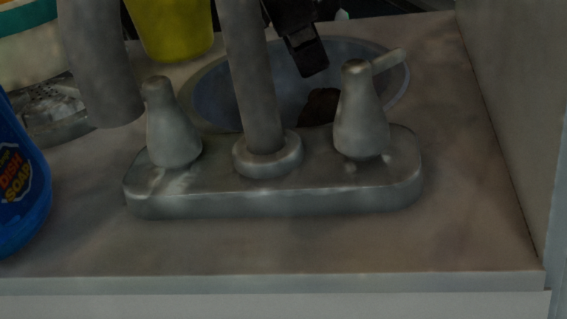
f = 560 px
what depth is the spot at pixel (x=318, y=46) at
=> ~0.380m
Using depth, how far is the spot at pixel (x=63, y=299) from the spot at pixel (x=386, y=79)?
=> ~0.262m
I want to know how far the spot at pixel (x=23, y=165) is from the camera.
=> ~0.282m
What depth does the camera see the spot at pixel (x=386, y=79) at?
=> ~0.414m
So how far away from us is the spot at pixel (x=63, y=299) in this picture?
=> ~0.278m
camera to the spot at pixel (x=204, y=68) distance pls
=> ~0.443m
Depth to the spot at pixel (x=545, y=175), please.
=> ~0.219m
